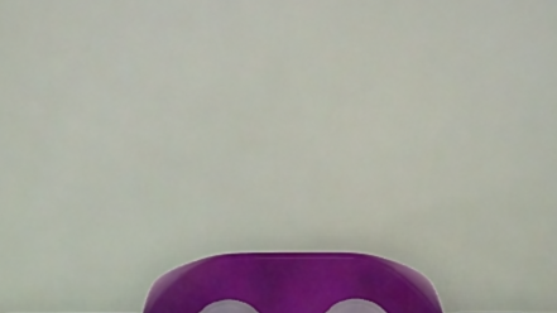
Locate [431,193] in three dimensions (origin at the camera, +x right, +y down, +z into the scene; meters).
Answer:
(0.028, 0.007, 0.156)

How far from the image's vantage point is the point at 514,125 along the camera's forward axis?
161 mm

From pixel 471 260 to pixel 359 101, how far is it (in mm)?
38

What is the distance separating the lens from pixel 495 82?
16.6 centimetres

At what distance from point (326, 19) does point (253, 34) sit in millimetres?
15

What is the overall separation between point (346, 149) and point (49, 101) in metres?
0.060

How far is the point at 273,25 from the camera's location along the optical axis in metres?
0.176

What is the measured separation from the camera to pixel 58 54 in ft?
0.581

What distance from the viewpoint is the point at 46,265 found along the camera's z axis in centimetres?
15.6

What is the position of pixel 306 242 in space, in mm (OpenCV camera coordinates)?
(5, 16, 154)

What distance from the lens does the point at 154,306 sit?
0.097 meters

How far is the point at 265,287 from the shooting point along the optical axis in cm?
9.7

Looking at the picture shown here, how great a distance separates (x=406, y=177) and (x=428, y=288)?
0.195 feet

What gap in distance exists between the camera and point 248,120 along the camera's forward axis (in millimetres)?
166

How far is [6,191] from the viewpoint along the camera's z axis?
6.43 inches

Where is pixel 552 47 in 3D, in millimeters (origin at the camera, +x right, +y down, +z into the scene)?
(54, -22, 168)
